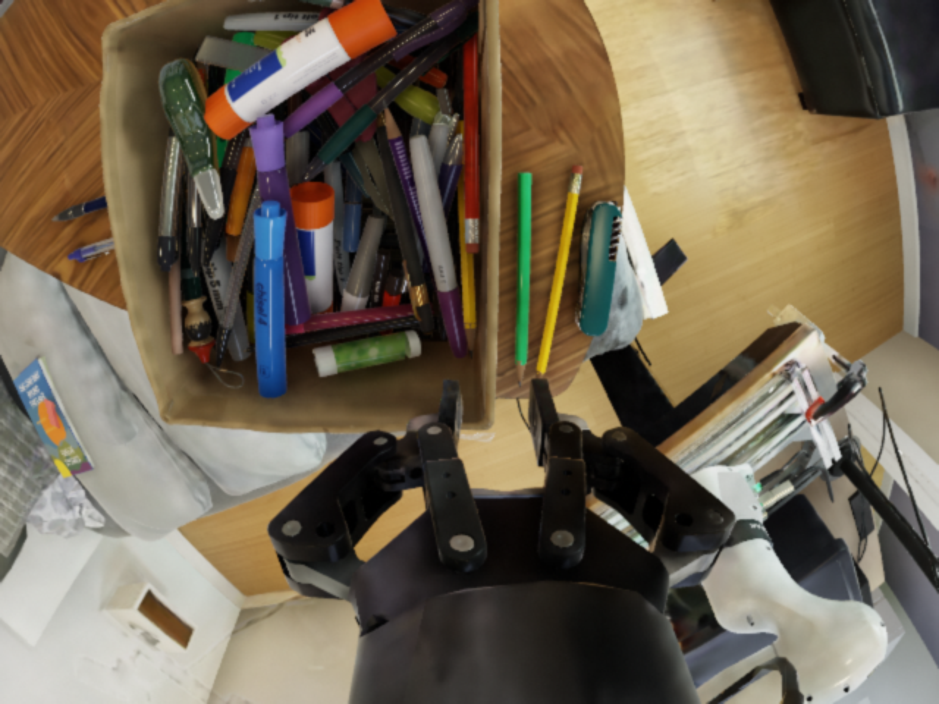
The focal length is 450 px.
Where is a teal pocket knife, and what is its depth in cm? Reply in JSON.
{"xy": [599, 220], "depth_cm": 27.1}
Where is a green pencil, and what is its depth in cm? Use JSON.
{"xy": [521, 341], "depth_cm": 31.9}
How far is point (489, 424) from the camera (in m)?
0.227
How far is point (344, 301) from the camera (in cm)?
27.4
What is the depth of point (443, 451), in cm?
14.7
